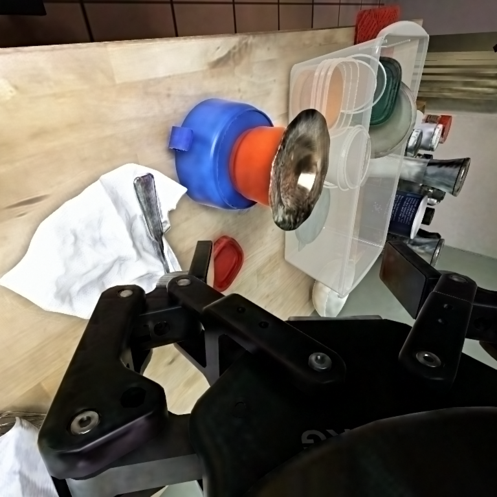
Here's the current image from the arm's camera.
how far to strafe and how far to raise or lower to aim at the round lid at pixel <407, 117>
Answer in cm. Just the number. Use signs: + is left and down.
(-21.9, -4.8)
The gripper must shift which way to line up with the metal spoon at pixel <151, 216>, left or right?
left
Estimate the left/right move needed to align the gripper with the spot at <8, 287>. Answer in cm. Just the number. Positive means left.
+18.6
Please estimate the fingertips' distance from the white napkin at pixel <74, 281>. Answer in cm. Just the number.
17.3
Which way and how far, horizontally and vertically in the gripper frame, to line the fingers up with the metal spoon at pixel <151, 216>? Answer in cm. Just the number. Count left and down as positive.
(+10.8, +2.4)
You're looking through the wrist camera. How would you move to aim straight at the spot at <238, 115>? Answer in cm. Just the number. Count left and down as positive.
(+2.8, -5.9)
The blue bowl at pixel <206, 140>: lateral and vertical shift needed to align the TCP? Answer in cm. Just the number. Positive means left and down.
(+5.6, -4.0)
